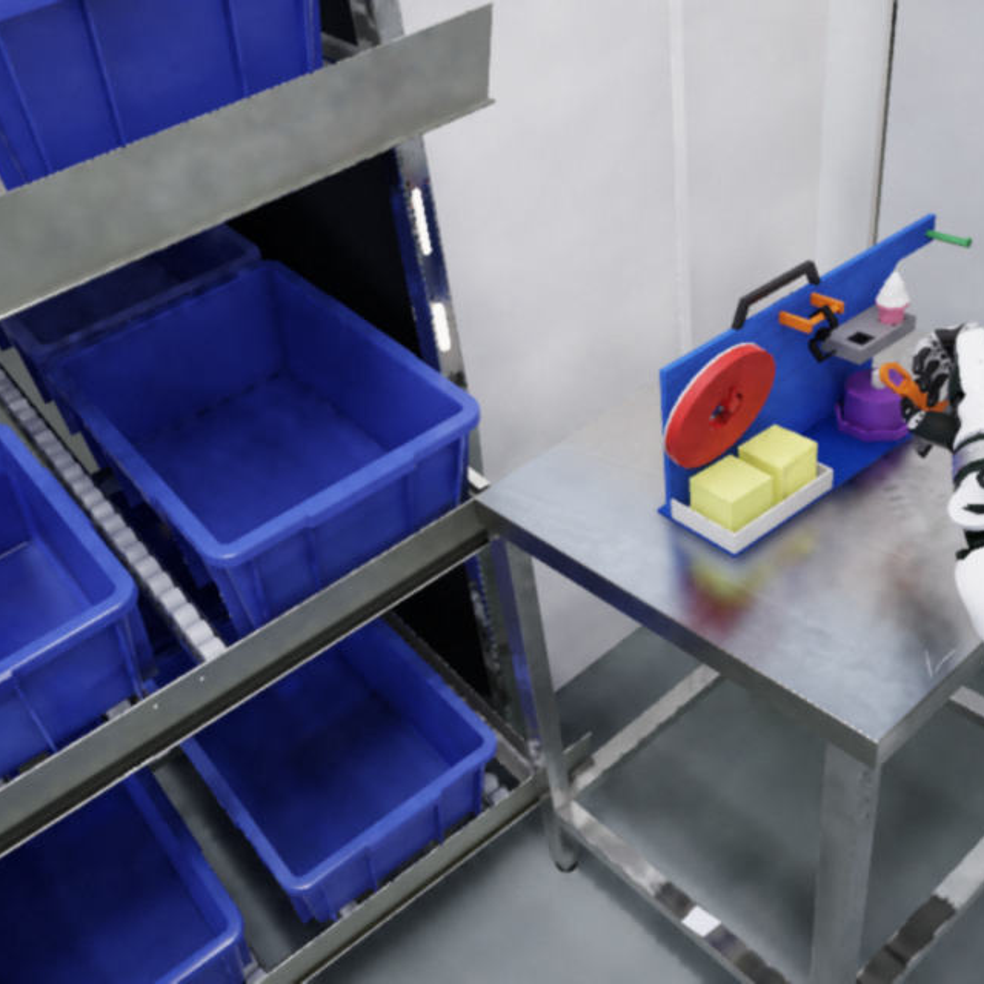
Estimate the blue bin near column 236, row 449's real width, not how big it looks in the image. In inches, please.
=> 16.2 inches
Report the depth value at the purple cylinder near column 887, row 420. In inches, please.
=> 46.0 inches
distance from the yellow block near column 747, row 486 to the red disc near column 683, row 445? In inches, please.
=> 3.4 inches
